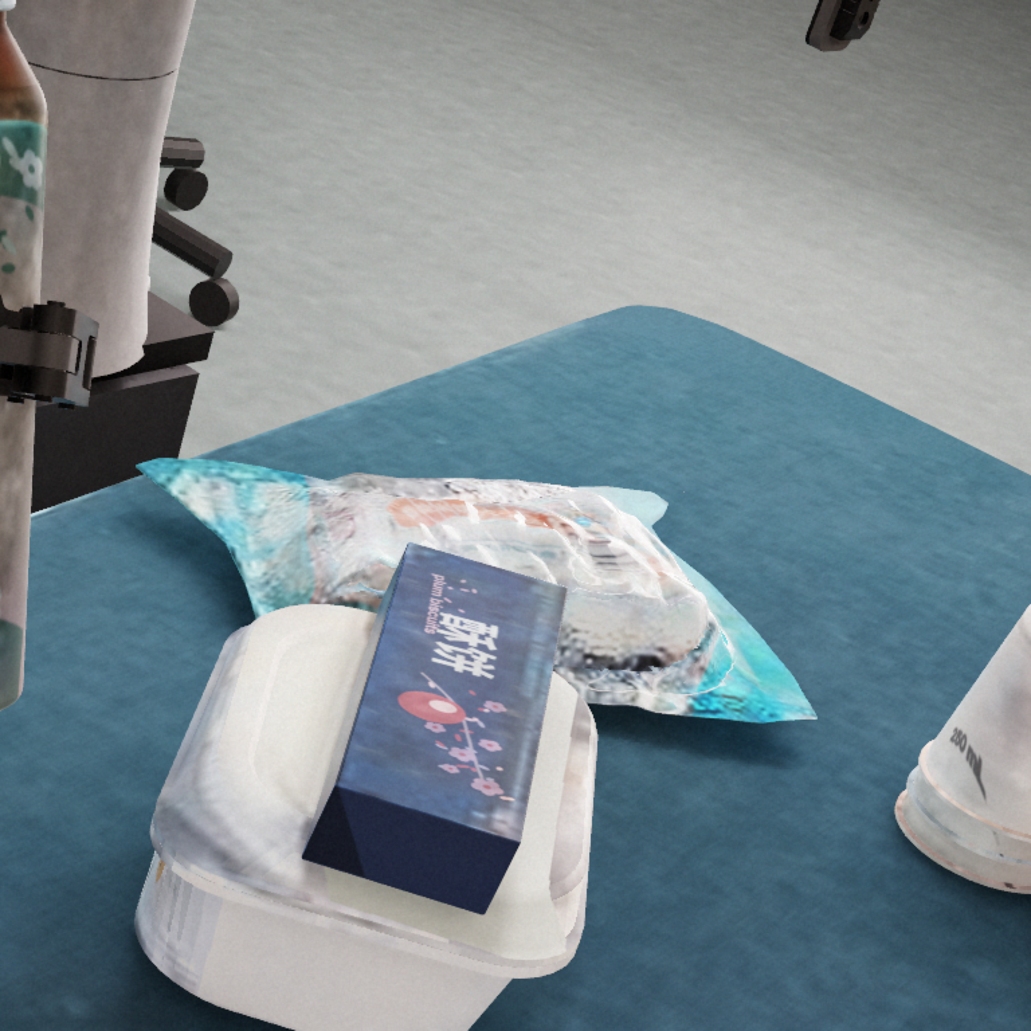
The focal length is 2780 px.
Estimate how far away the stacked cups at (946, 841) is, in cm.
110.5
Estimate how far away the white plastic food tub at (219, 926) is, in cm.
90.6
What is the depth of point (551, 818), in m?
0.897
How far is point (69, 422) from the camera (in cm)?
127.8
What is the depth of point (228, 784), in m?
0.865
